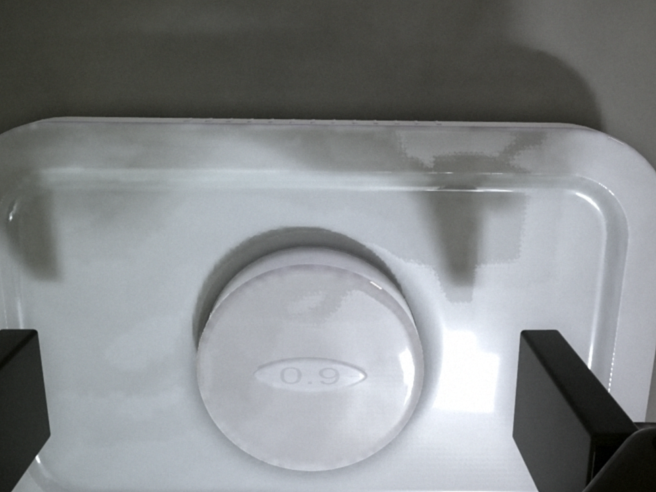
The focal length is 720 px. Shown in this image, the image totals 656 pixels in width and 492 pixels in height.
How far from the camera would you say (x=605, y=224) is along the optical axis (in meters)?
0.158

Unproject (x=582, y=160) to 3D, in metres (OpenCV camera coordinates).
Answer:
(0.054, -0.018, 0.152)

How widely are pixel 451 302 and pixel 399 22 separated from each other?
0.070 meters

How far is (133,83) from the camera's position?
0.180 metres

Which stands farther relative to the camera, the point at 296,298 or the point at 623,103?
the point at 623,103

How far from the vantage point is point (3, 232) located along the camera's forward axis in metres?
0.158

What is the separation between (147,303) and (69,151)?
0.124 feet

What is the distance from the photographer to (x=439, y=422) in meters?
0.172

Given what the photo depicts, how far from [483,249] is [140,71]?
0.095 m

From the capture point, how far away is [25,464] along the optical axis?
0.396 ft

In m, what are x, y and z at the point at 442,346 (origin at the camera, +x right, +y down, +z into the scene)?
(0.027, 0.023, 0.166)

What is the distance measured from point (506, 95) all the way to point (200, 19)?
0.079 m

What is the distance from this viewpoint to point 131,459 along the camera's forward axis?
17.6 cm

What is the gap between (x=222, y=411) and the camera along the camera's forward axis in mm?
158

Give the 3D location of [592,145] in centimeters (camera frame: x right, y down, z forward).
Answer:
(5.6, -2.1, 15.1)

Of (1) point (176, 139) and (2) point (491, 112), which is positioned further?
(2) point (491, 112)

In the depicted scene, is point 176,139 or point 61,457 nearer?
point 176,139

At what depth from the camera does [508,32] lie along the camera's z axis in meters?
0.176

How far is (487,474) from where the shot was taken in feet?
0.579

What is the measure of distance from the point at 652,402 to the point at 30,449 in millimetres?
166

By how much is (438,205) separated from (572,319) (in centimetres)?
4.2
